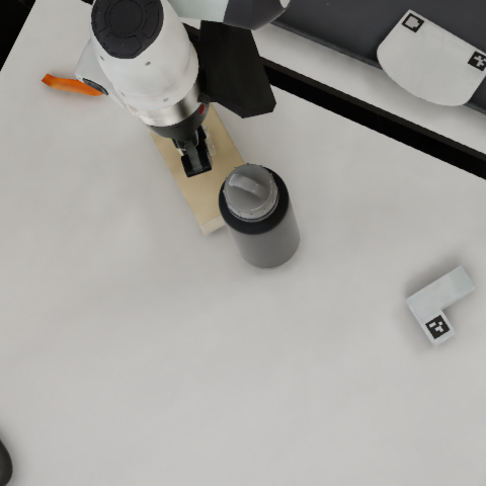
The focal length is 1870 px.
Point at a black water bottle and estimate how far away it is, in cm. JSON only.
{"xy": [276, 235], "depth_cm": 192.5}
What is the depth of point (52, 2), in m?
2.17
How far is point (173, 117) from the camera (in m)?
1.85
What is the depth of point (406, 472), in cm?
204.2
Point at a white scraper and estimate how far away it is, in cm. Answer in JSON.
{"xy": [408, 51], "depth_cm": 210.1}
